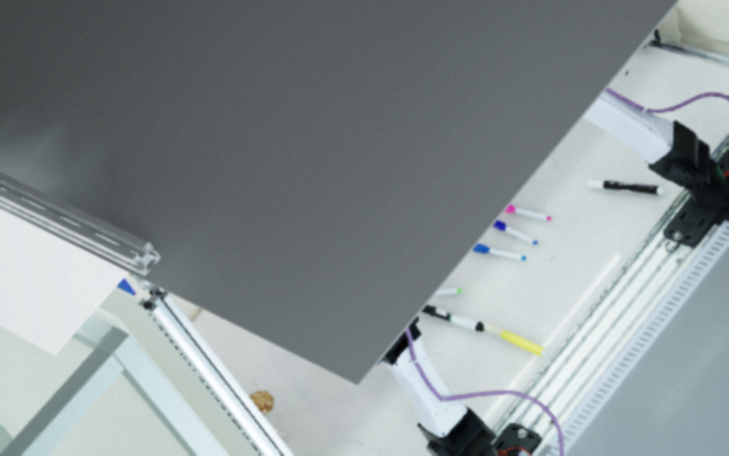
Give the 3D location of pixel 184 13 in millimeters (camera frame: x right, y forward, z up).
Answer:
(-235, 2986, 280)

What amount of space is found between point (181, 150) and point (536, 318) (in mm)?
1126

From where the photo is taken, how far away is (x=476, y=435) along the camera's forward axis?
139.60 inches

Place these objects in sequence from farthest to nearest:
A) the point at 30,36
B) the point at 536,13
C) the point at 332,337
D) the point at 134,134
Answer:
the point at 30,36 > the point at 134,134 > the point at 536,13 > the point at 332,337

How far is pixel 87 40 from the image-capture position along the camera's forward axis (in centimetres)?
304.1

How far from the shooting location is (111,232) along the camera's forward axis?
2705 millimetres

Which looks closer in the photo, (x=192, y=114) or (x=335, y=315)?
(x=335, y=315)

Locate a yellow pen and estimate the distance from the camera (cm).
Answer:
(528, 346), 372.1 cm

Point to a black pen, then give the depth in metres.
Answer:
[642, 190], 3.844 metres

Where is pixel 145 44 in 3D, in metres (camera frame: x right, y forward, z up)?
(-0.284, 2.977, 0.238)

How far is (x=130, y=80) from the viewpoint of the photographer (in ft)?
9.649

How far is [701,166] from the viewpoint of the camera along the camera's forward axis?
12.191 feet

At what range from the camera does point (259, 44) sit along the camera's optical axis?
287.2 centimetres

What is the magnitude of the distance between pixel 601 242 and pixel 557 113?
4.239 feet

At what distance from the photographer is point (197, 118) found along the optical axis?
2.828 m

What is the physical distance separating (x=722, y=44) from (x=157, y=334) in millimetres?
1577

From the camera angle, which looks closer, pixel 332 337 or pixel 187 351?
pixel 332 337

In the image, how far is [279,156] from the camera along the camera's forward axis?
2713mm

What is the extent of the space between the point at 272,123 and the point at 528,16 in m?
0.336
